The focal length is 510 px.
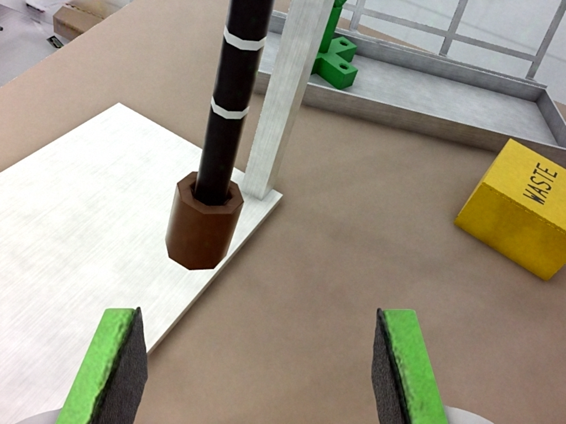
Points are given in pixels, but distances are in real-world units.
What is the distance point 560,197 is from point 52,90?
1.491ft

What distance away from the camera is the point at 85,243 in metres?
0.34

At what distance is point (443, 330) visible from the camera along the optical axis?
37.9 centimetres

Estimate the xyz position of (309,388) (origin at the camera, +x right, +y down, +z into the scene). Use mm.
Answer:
(17, 111, 321)

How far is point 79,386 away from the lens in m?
0.10

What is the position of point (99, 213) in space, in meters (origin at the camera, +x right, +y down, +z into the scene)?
(-0.130, 0.001, 0.364)

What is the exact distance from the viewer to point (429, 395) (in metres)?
0.10

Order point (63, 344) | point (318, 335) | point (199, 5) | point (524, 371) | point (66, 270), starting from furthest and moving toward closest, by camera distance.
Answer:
point (199, 5) > point (524, 371) > point (318, 335) > point (66, 270) > point (63, 344)

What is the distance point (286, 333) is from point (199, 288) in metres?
0.07

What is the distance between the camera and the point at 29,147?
40.2cm

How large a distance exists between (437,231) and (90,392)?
39.8cm

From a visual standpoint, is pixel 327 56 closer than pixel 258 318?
No

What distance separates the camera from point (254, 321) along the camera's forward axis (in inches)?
13.57

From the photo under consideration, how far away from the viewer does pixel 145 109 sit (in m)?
0.47

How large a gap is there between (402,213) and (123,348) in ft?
1.25

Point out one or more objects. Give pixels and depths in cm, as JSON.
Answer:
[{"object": "hood", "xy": [200, 232], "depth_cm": 20.3}, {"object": "yellow box", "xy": [514, 216], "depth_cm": 43.0}, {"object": "grey container", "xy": [388, 89], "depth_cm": 59.9}]

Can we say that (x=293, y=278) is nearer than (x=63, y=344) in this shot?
No

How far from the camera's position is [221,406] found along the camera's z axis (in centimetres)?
29.9
